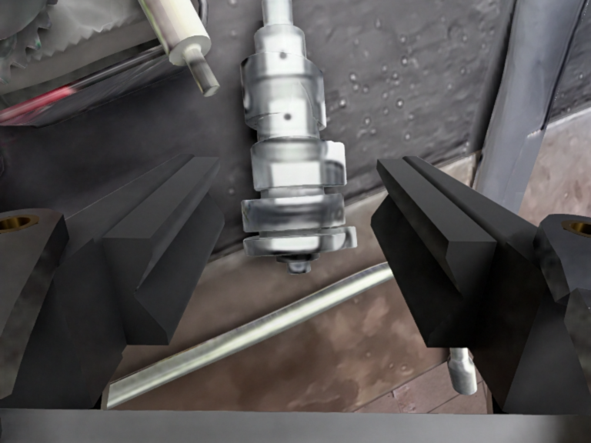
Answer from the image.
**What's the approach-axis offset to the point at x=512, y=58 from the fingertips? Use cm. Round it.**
7 cm.

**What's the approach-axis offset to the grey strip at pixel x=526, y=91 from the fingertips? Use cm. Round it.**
7 cm.

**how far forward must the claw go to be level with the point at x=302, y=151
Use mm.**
7 mm.

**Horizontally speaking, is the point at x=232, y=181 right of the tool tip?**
No.

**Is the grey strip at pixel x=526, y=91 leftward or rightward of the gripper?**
Right.

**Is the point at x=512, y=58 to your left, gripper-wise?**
No.

